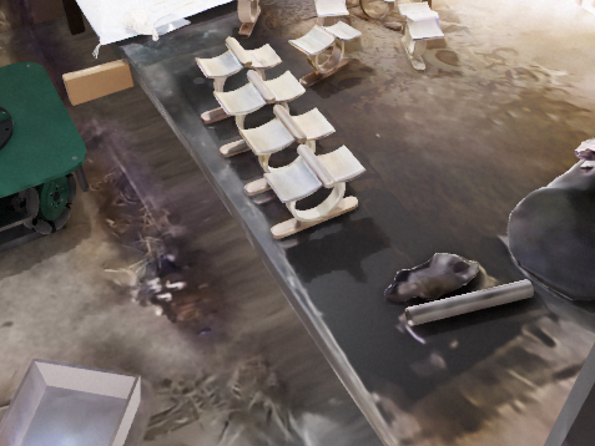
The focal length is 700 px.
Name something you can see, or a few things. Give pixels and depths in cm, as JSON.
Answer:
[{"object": "cream winged stand", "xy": [328, 0], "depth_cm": 121.3}, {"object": "light brown rectangular block", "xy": [86, 80], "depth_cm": 121.5}, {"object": "crumpled dark grey scrap", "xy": [404, 284], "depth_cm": 84.7}, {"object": "steel bar", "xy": [444, 304], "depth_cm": 81.9}]

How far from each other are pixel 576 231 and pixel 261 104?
0.447 metres

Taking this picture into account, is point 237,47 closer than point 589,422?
No

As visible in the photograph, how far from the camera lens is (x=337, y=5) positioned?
3.969 feet

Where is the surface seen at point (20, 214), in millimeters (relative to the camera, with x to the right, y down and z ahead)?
(-622, -18, 1551)

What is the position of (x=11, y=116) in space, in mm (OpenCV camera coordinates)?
(-687, -257, 1661)

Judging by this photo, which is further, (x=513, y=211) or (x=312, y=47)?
(x=312, y=47)

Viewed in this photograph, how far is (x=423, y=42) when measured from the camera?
3.819 feet

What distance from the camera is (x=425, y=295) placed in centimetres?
84.4

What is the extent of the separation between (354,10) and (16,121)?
85.9cm

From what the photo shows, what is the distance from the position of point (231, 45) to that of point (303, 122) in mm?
195

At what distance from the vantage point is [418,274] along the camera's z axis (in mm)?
859

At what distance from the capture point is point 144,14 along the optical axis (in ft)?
4.181

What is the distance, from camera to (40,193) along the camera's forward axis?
1610 millimetres

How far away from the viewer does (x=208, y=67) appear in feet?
3.442

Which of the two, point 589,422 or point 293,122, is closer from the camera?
point 589,422

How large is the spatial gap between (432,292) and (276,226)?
223 mm

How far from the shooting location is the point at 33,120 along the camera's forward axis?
1.648 metres
